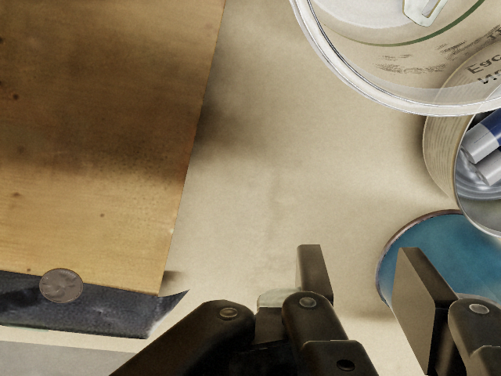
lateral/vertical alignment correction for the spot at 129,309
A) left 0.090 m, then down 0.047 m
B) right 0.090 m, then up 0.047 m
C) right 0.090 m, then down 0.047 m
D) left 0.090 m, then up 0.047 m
A
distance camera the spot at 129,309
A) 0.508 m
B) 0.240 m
B
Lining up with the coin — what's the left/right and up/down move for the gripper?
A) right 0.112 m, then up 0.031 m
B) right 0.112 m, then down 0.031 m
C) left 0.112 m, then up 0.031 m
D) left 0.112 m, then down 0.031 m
D
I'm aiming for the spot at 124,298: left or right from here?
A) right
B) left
B
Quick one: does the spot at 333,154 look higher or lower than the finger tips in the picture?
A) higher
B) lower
A
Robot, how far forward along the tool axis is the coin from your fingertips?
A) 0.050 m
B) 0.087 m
A
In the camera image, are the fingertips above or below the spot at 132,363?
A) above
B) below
A
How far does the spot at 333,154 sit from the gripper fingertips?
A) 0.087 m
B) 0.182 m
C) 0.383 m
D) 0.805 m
A
